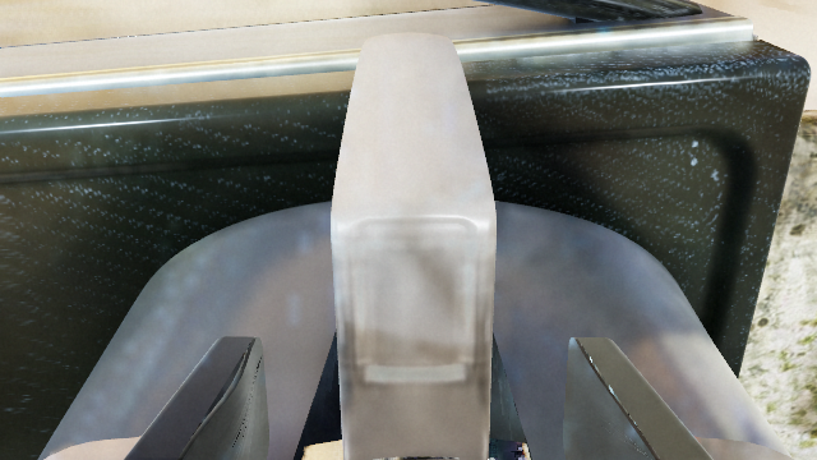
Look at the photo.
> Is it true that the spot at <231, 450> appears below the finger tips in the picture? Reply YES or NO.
YES.
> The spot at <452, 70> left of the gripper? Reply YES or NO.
NO
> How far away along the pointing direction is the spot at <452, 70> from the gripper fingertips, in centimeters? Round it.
Around 7 cm forward.
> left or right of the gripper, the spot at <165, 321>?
Left, no doubt.
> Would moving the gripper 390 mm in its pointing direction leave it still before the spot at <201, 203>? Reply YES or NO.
NO
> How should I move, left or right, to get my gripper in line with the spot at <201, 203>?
My answer: left.
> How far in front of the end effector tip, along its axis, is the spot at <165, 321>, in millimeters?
92 mm along the approach axis.
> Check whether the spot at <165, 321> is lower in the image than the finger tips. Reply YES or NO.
NO.
